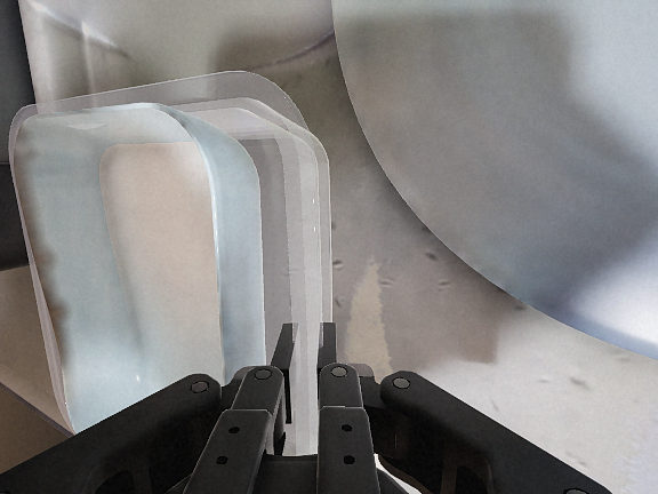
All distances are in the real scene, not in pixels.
The vector from point 56,321 to point 367,363 has a length of 18.4 cm.
Going straight from point 265,28 to point 338,384 covers 15.8 cm.
Measured from the camera, point 582,205 is 11.4 cm away.
In the depth comparison of point 63,276 and point 265,28, the closer one is point 265,28.
Point 56,321 has a depth from the camera of 22.1 cm.
